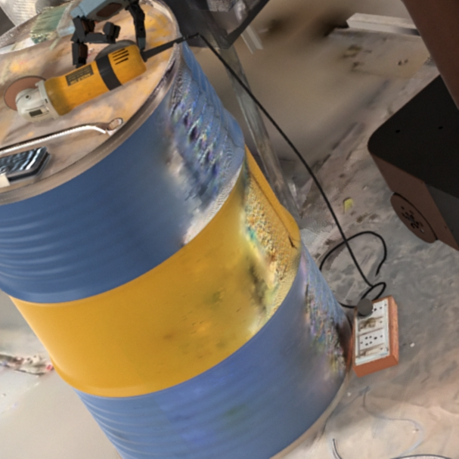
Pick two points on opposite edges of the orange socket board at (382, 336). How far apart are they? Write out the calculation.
Actual size ≈ 10.2 cm
Edges: (353, 336), (398, 336)
Size in the image = 398 - 353 = 45 px
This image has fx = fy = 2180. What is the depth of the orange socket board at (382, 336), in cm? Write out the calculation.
Distance from the camera = focal length * actual size / size in the image = 2180 * 10.2 / 45 = 494.1 cm
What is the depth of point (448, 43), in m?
4.571
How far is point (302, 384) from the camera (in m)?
4.674
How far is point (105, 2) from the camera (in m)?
4.353
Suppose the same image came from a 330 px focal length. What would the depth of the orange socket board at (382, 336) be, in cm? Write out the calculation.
Distance from the camera = focal length * actual size / size in the image = 330 * 10.2 / 45 = 74.8 cm
